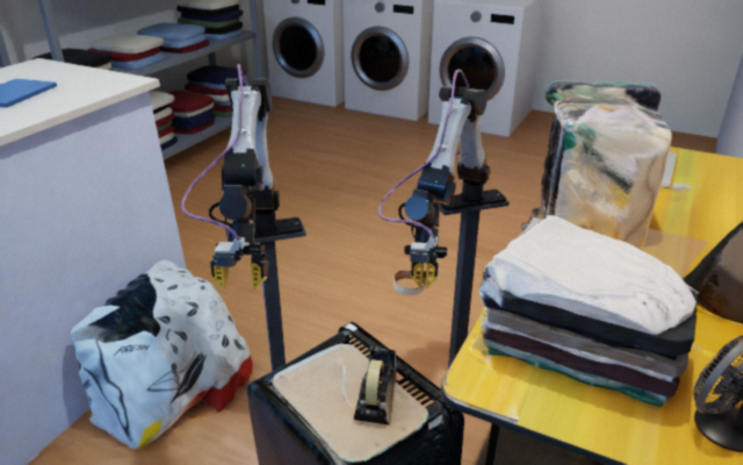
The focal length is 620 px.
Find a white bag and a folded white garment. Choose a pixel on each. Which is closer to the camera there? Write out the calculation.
White bag: at (170, 312), depth ≈ 199.2 cm
Folded white garment: at (535, 257), depth ≈ 123.5 cm
Compare the depths: 123.5 < 199.2
Closer: folded white garment
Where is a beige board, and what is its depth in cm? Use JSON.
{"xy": [326, 372], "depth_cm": 143.8}
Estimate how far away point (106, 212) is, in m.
1.985
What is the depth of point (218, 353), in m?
2.079
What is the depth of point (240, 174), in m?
1.326
